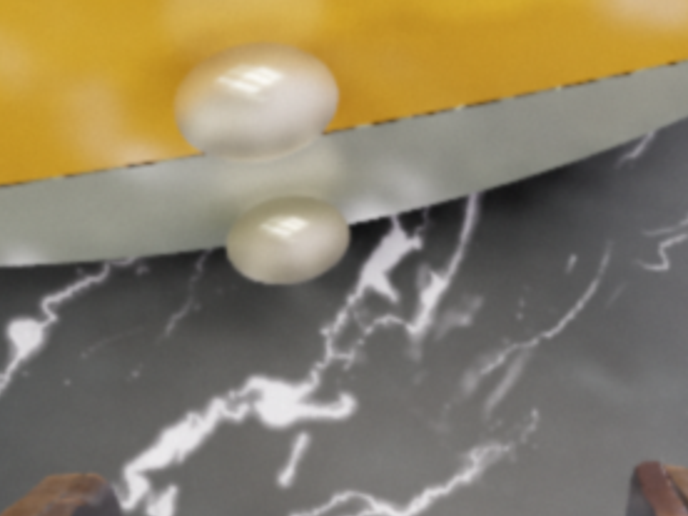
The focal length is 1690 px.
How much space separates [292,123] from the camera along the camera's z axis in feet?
0.76

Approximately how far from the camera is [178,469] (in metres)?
0.36

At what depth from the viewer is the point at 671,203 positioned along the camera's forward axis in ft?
1.23

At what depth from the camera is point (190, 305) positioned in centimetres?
37.1

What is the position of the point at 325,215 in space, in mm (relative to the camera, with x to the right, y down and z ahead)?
(-3, -8, 308)

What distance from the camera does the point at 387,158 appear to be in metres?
0.30

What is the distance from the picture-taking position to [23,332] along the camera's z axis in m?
0.37

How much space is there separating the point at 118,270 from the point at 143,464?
0.141ft

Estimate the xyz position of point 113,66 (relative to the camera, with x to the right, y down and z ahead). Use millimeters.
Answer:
(-32, -27, 236)

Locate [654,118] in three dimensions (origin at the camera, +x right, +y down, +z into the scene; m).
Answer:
(0.058, -0.026, 0.313)

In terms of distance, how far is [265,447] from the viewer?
363 mm

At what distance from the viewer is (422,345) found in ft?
1.21

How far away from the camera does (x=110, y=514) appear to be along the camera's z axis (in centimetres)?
14.5

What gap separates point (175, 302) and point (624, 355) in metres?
0.10
